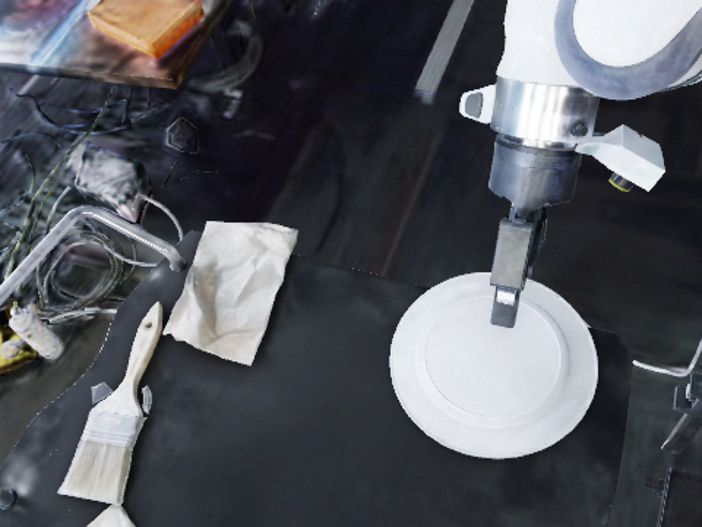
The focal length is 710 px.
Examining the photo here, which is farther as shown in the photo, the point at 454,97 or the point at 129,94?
the point at 129,94

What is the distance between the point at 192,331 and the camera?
2.343 ft

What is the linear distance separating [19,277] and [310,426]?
325mm

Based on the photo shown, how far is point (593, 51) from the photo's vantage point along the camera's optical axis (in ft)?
1.547

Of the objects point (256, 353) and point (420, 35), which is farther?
point (420, 35)

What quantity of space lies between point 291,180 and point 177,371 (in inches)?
43.79

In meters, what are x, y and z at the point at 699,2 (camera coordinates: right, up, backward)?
(0.211, 0.158, -0.438)

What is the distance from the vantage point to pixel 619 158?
1.862 ft

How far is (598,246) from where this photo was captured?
1.561 meters

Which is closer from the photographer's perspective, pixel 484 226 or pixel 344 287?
pixel 344 287

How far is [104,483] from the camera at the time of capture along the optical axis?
64.9 centimetres

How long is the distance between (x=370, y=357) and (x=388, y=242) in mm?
958

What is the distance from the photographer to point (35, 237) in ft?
5.769

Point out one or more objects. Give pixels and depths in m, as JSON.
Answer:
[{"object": "paintbrush", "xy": [100, 482], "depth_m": 0.651}, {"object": "crumpled off-white sheet", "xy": [214, 293], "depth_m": 0.758}, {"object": "white plate", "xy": [492, 372], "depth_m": 0.659}]

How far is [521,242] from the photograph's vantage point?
60.1 centimetres

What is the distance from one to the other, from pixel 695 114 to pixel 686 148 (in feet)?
0.364

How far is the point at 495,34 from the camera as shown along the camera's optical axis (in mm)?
1973

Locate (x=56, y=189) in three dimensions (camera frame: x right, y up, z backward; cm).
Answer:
(-78.5, 19.7, -187.9)
